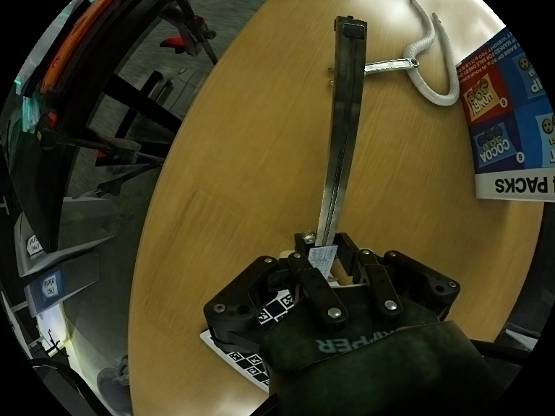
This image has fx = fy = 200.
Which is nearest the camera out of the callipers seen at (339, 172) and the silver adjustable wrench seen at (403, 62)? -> the callipers
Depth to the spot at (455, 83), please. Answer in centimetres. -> 19.1 centimetres
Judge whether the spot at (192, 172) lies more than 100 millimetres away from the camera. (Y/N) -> Y
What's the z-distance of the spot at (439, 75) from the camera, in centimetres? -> 20.6 centimetres
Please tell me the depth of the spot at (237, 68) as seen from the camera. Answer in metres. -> 0.214 metres
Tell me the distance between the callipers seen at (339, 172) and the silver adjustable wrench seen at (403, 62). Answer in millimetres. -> 238 millimetres
